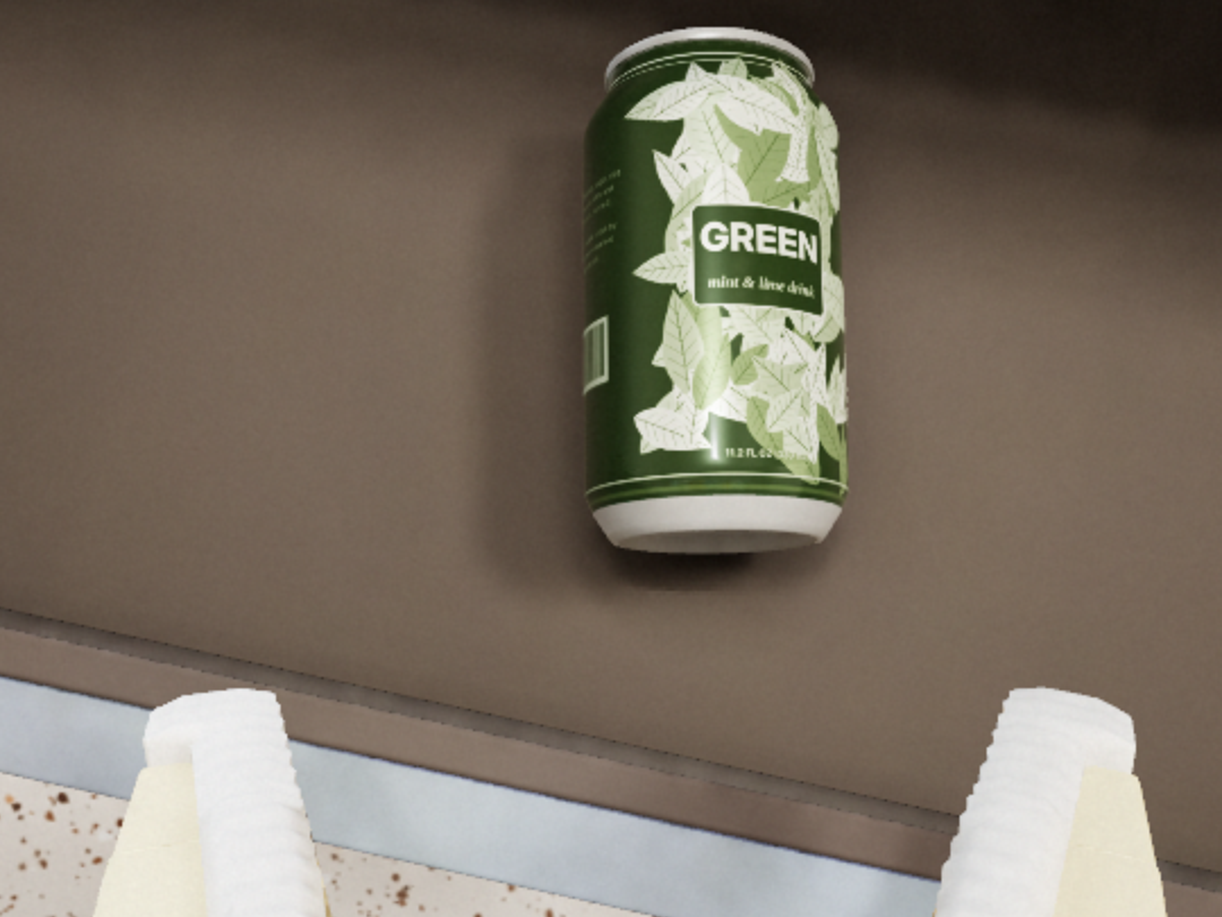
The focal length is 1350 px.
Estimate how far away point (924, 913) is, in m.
0.262
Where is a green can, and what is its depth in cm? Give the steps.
Location: (727, 161)
Opposite edges: (712, 27), (717, 552)
Size in the image = sqrt((717 - 712)^2 + (552 - 27)^2) = 525 px
True size ≈ 13.1 cm
Depth = focal length * true size / size in the image = 1350 * 13.1 / 525 = 33.7 cm
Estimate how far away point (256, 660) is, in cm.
36.6
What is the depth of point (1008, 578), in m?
0.370
